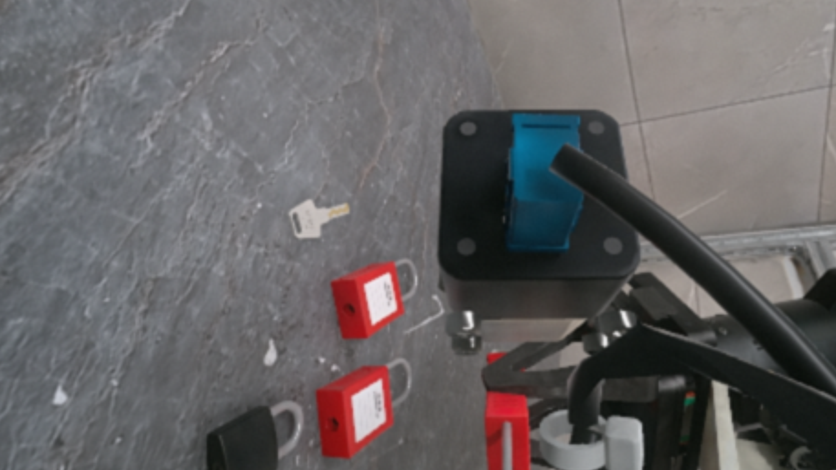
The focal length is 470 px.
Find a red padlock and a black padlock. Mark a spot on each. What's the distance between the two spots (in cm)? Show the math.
Red padlock: at (364, 308), depth ≈ 28.9 cm
Black padlock: at (231, 448), depth ≈ 20.5 cm
Difference in the image plane ≈ 5.7 cm
Depth difference = 28.9 − 20.5 = 8.4 cm
Distance = √(difference in the image plane² + depth difference²) = √(5.7² + 8.4²) = 10.2 cm
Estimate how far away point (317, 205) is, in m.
0.293
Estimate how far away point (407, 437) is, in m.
0.349
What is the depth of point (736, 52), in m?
0.643
